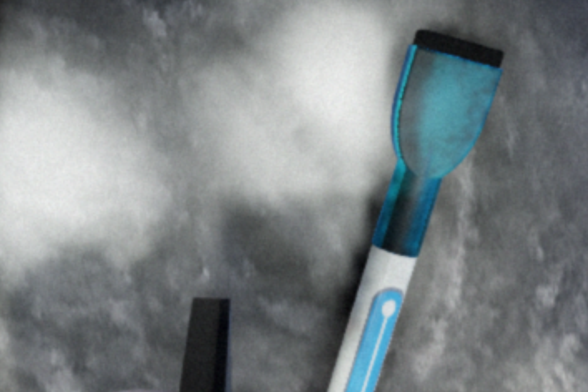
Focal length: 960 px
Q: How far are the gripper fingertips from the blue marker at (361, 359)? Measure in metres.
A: about 0.040 m
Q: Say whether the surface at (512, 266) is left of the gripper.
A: no
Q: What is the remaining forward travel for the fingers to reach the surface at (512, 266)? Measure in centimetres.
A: about 4.8 cm
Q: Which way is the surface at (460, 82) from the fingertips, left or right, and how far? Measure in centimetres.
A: 1.3 cm right
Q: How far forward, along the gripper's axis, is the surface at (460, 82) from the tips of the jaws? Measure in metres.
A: about 0.043 m
